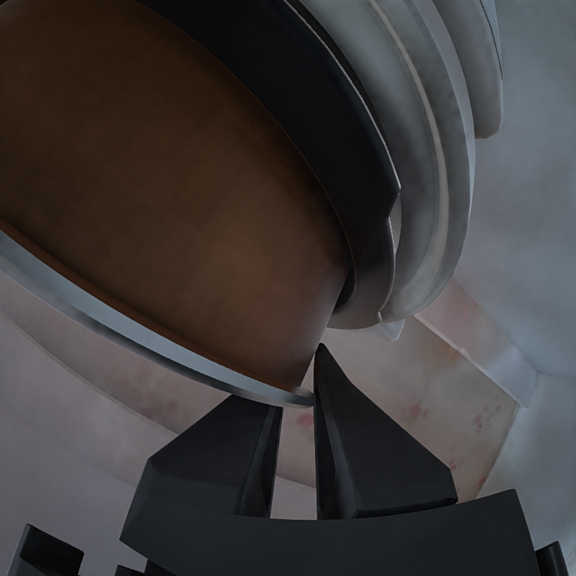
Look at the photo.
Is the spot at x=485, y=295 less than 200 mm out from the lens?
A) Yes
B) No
B
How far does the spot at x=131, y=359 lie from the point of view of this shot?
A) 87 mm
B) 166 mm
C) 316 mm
C
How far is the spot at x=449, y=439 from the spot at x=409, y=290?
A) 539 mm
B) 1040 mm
A
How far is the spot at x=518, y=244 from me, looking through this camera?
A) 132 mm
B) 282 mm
B
